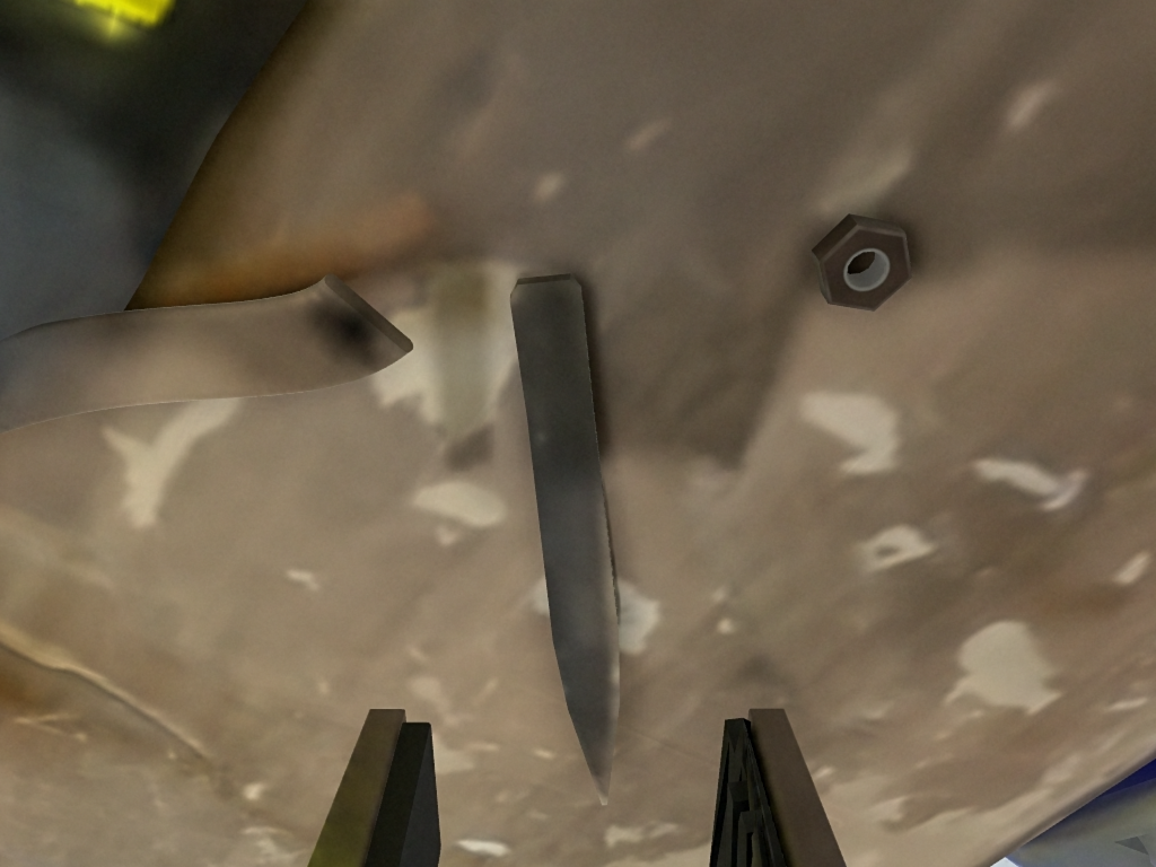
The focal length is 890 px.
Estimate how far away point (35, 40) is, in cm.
9.3
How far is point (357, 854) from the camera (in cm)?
7.9
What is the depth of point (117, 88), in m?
0.098
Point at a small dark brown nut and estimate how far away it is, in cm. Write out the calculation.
Position in the image: (870, 234)
Edge pixels: (825, 297), (899, 227)
Span in the image = √((899 − 825)² + (297 − 227)²) = 102 px
Actual span ≈ 1.3 cm
Depth = focal length × actual span / span in the image = 890 × 1.3 / 102 = 11.3 cm
